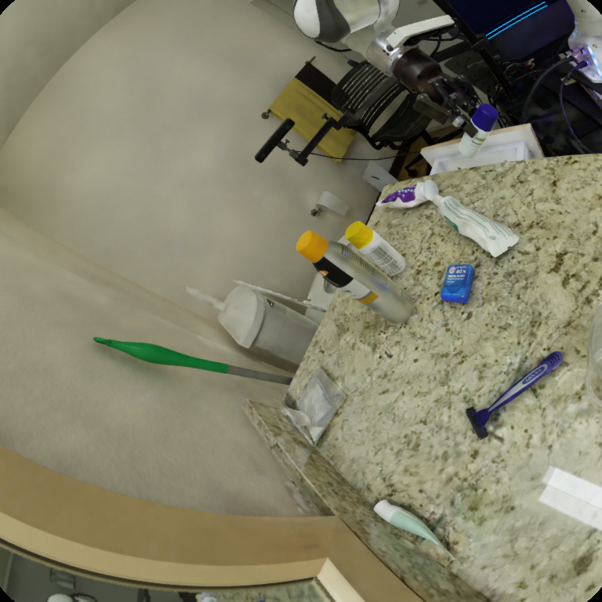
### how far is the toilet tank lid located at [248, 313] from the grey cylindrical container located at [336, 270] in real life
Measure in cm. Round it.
74

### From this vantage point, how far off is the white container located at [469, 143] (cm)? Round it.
37

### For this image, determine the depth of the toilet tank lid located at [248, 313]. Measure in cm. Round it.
103

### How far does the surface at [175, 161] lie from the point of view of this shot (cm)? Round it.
134

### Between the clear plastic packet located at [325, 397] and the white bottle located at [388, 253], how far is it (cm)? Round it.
25

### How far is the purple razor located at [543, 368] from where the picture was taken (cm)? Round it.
21

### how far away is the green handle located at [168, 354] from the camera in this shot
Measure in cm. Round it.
45

